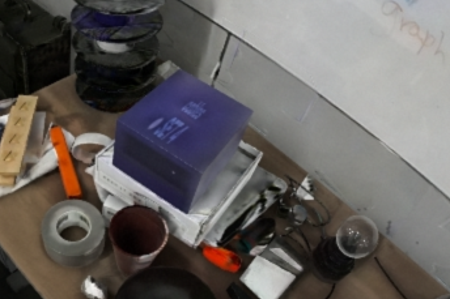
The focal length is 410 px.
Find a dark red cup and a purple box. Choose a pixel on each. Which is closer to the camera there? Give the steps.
Dark red cup: at (128, 240), depth ~ 69.9 cm
Purple box: at (166, 139), depth ~ 58.4 cm
Depths: 58.4 < 69.9
Answer: purple box
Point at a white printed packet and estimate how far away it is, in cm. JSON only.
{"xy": [38, 161], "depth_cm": 79.0}
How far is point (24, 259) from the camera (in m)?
0.669
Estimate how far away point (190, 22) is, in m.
0.989
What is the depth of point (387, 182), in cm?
83.5
